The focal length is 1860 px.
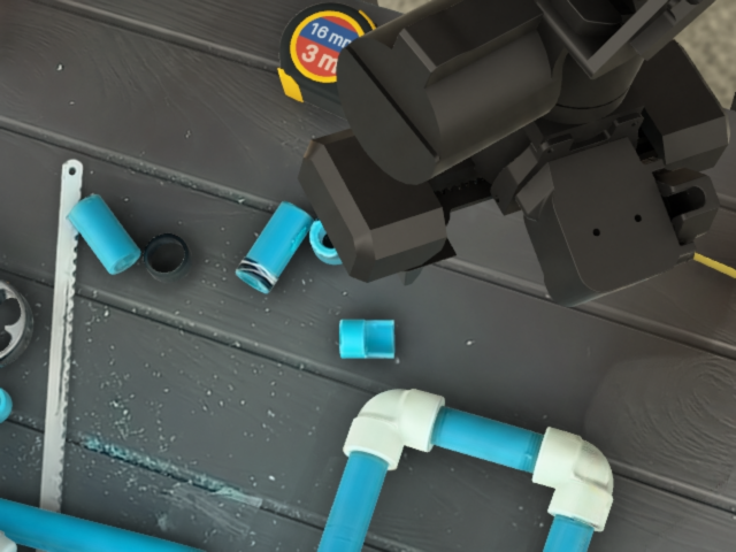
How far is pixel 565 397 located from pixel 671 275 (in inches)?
3.52

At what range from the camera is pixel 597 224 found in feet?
2.431

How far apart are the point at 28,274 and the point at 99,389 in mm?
80

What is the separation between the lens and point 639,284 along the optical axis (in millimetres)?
1015

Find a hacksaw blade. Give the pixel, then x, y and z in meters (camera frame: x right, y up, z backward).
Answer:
(67,228), at (-0.169, 0.027, -1.048)

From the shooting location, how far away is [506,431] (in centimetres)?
96.9

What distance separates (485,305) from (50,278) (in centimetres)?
24.5

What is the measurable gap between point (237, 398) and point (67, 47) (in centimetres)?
23.3

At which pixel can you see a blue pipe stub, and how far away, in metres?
[251, 269], 1.011 metres

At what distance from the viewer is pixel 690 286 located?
1013 mm

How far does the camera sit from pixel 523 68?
0.664m

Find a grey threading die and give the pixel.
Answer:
[24, 329]

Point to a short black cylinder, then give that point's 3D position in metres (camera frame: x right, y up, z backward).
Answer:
[176,277], at (-0.106, -0.001, -1.031)

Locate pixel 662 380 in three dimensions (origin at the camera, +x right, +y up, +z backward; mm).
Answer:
(159, -56, -1000)

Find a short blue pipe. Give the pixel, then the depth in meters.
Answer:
[102, 237], 1.024 meters

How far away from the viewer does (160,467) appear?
101.1 cm

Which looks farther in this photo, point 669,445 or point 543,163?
point 669,445

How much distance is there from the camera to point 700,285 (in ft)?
3.322

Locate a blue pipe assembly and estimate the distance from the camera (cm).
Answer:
(390, 412), 97.4 cm

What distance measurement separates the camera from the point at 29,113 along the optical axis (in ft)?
3.510

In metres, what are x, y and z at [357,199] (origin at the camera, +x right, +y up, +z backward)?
(-0.004, 0.031, -0.749)

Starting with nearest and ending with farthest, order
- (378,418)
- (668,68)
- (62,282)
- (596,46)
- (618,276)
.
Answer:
(596,46)
(618,276)
(668,68)
(378,418)
(62,282)

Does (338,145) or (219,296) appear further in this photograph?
(219,296)
